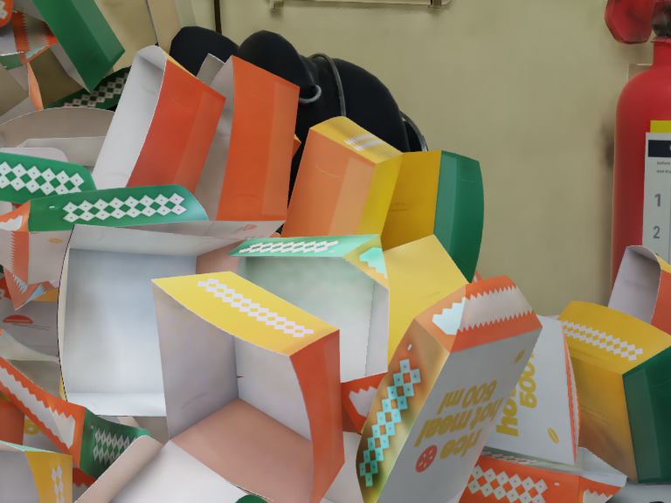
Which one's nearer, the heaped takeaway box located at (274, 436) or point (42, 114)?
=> Checking the heaped takeaway box located at (274, 436) against point (42, 114), the one with less depth is the heaped takeaway box located at (274, 436).
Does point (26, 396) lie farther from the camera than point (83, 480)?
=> no
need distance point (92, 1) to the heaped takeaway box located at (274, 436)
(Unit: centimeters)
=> As the crow flies, point (92, 1) to the heaped takeaway box located at (274, 436) is 50.5 cm.
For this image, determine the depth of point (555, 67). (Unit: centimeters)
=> Seen from the camera, point (555, 67) lies at a depth of 145.2 cm.
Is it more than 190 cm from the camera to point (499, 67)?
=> no
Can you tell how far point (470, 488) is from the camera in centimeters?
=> The range from the camera to point (470, 488) is 83.8 cm.
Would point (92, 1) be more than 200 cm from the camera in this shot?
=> no
